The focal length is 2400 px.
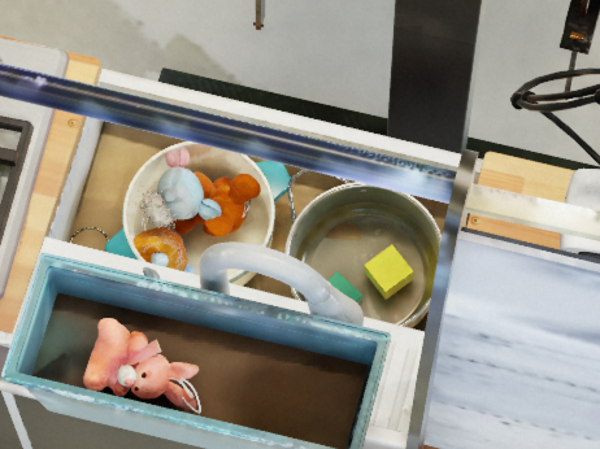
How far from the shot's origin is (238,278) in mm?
1958

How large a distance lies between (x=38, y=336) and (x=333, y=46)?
3.104 ft

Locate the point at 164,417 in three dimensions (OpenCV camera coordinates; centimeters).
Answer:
(-9.5, 13.6, 168.6)

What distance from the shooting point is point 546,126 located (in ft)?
8.47

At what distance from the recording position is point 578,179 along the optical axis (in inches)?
65.44

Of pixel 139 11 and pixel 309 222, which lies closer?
pixel 309 222

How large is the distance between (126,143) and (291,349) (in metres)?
0.36

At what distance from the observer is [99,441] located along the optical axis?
2.01 meters

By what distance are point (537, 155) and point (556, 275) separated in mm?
1077

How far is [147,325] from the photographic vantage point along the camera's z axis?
175.9 centimetres

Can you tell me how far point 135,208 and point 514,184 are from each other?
31.9cm

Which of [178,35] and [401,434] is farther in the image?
[178,35]

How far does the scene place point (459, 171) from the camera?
1374 millimetres

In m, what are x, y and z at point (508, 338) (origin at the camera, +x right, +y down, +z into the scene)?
(0.137, 0.075, 1.574)

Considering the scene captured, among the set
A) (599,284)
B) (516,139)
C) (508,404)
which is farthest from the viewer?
(516,139)

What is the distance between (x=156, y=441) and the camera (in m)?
1.96

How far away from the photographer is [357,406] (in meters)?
1.74
